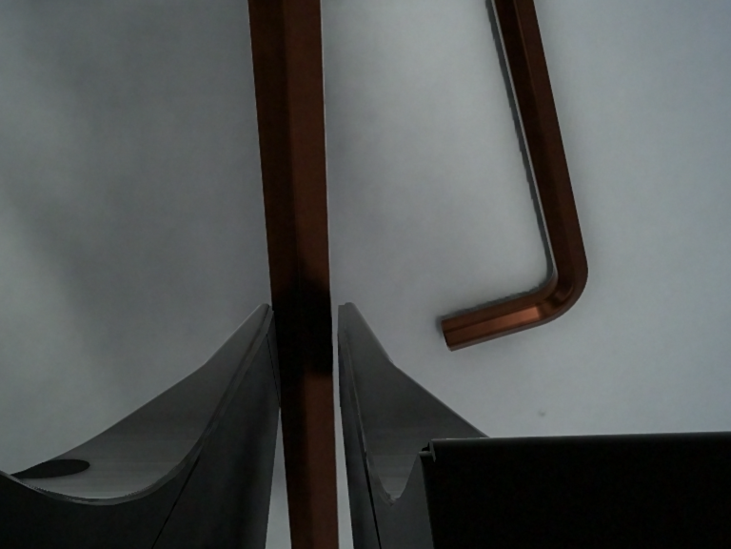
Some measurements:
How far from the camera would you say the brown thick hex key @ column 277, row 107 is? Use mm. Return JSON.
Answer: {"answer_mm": 118}
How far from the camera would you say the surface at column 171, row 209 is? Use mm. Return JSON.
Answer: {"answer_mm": 194}
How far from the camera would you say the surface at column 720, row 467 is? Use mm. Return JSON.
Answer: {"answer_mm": 32}
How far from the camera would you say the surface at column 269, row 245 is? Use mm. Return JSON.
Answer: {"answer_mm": 132}
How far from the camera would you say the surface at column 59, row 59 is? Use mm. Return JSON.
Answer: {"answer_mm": 172}
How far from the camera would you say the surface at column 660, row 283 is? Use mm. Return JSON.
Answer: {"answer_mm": 217}
